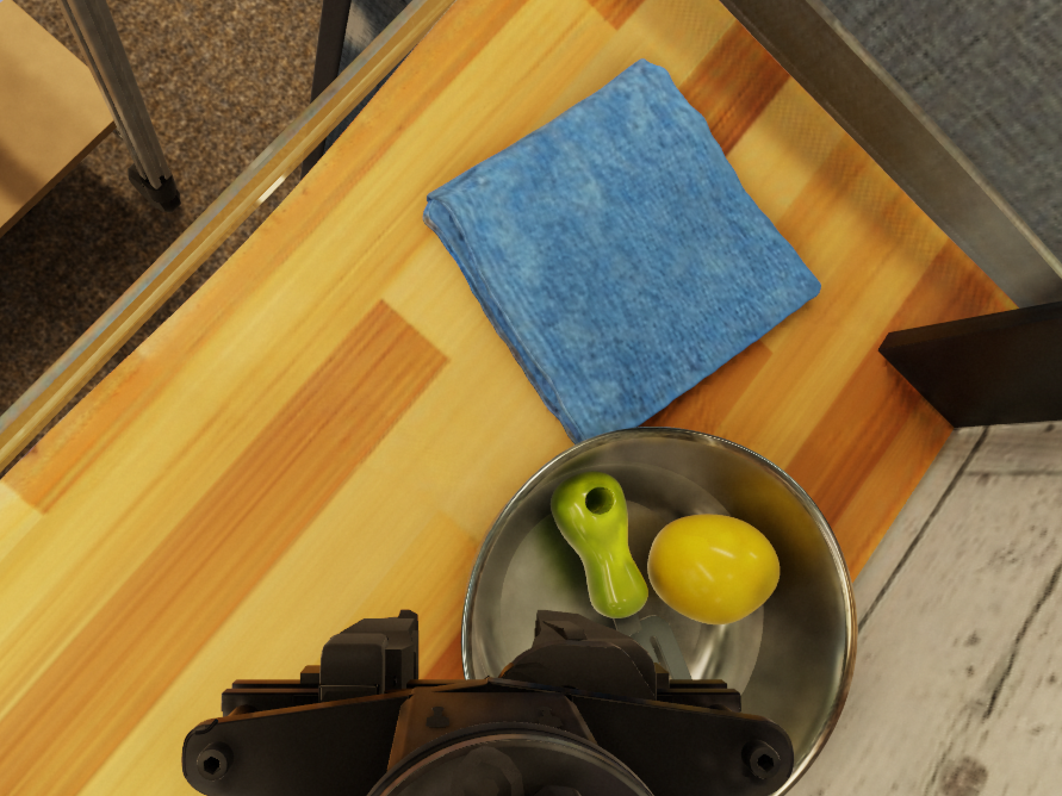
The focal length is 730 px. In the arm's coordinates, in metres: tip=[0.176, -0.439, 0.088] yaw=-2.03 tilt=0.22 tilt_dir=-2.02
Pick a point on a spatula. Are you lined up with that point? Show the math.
Spatula: at (620, 572)
Where the gripper would land: (471, 655)
Gap right in the image ≈ 0.050 m
Gap up in the image ≈ 0.018 m
Image right, in the arm's axes = (cos(yaw), sin(yaw)) = (cos(-2.03), sin(-2.03)) = (-0.443, -0.896)
Image up, in the arm's axes = (-sin(yaw), cos(yaw)) = (0.896, -0.443)
Move = gap right × image right + gap up × image up = 0.050 × (-0.443, -0.896) + 0.018 × (0.896, -0.443) = (-0.006, -0.053) m
Goal = tip + move = (0.176, -0.439) + (-0.006, -0.053) = (0.170, -0.492) m
Length of the move = √((-0.006)² + (-0.053)²) = 0.053 m
Lined up (within 0.02 m)? 0.053 ≥ 0.02, so no
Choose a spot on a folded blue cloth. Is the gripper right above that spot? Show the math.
Folded blue cloth: at (612, 197)
Where the gripper would land: (471, 655)
Gap right in the image ≈ 0.060 m
Gap up in the image ≈ 0.143 m
Image right, in the arm's axes = (cos(yaw), sin(yaw)) = (cos(-2.03), sin(-2.03)) = (-0.443, -0.896)
Image up, in the arm's axes = (-sin(yaw), cos(yaw)) = (0.896, -0.443)
Move = gap right × image right + gap up × image up = 0.060 × (-0.443, -0.896) + 0.143 × (0.896, -0.443) = (0.102, -0.117) m
Goal = tip + move = (0.176, -0.439) + (0.102, -0.117) = (0.278, -0.556) m
Length of the move = √(0.102² + (-0.117)²) = 0.155 m
Lined up (within 0.02 m)? 0.155 ≥ 0.02, so no
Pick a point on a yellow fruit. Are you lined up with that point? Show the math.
Yellow fruit: at (702, 576)
Where the gripper would land: (471, 655)
Gap right in the image ≈ 0.073 m
Gap up in the image ≈ 0.017 m
Image right, in the arm's axes = (cos(yaw), sin(yaw)) = (cos(-2.03), sin(-2.03)) = (-0.443, -0.896)
Image up, in the arm's axes = (-sin(yaw), cos(yaw)) = (0.896, -0.443)
Move = gap right × image right + gap up × image up = 0.073 × (-0.443, -0.896) + 0.017 × (0.896, -0.443) = (-0.017, -0.073) m
Goal = tip + move = (0.176, -0.439) + (-0.017, -0.073) = (0.159, -0.512) m
Length of the move = √((-0.017)² + (-0.073)²) = 0.075 m
Lined up (within 0.02 m)? 0.075 ≥ 0.02, so no
